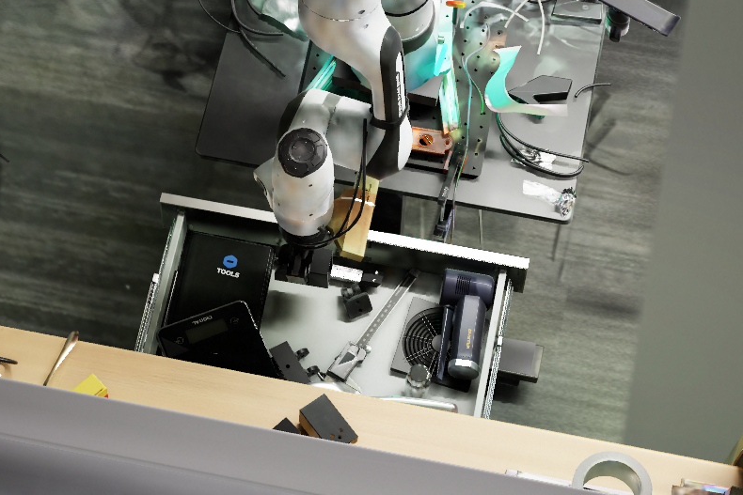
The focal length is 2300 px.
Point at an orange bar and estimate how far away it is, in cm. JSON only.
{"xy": [441, 146], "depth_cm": 359.4}
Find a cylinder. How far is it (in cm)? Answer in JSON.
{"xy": [415, 377], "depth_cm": 340.5}
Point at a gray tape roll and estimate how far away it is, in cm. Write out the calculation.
Position in the image: (634, 471)
Opposite edges: (577, 467), (648, 475)
Size in the image = √((648 - 577)² + (475 - 467)²) = 71 px
Physical size ≈ 9.6 cm
Distance from the camera = focal length · physical size / size in the image = 2300 · 9.6 / 71 = 311.0 cm
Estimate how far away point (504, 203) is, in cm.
357.9
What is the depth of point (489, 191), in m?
3.589
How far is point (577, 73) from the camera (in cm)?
367.9
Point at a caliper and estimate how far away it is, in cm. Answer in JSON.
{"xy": [341, 372], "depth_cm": 346.3}
